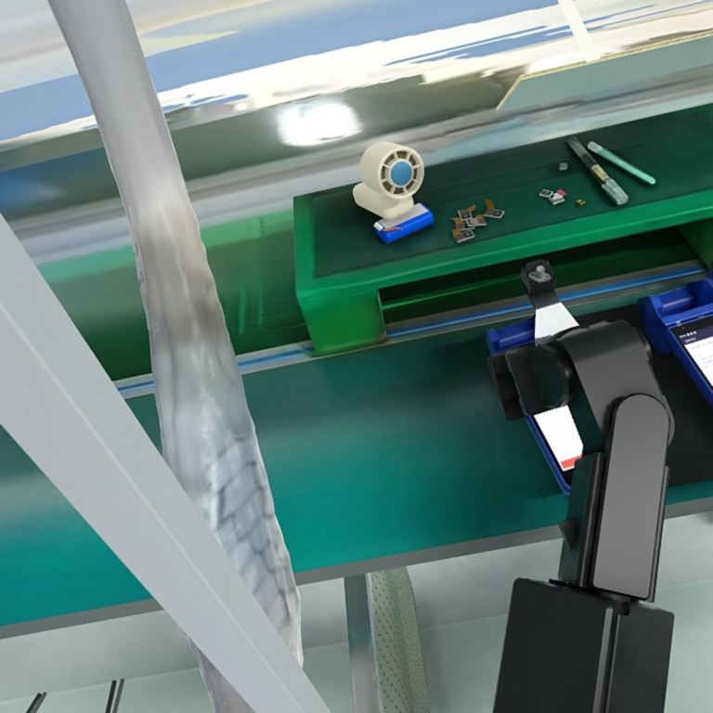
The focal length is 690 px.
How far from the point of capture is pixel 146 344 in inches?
39.48

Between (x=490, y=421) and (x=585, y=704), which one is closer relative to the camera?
(x=585, y=704)

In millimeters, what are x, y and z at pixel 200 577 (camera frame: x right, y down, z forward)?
(-63, 90, 278)

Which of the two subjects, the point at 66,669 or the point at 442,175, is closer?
the point at 442,175

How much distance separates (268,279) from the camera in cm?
105.4

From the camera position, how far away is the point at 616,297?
0.873 m

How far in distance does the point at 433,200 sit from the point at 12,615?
2.290 ft

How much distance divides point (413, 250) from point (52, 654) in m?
1.207

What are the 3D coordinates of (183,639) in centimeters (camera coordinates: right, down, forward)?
(-35.8, 58.4, 142.3)

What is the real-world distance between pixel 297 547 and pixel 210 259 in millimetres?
575

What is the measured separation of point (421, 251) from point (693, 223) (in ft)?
1.180

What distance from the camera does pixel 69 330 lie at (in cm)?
21.0

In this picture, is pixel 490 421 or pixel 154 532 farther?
pixel 490 421

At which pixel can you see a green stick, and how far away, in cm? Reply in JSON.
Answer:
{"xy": [649, 178], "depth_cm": 84.3}

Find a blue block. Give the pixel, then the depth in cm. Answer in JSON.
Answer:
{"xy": [420, 211], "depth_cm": 87.5}

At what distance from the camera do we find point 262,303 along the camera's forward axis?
40.04 inches

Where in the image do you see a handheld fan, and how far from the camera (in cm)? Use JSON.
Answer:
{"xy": [388, 175], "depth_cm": 80.1}

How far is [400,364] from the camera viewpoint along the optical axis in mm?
867

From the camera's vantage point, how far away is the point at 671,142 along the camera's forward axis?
90.9 cm

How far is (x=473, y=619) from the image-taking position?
1.331 metres
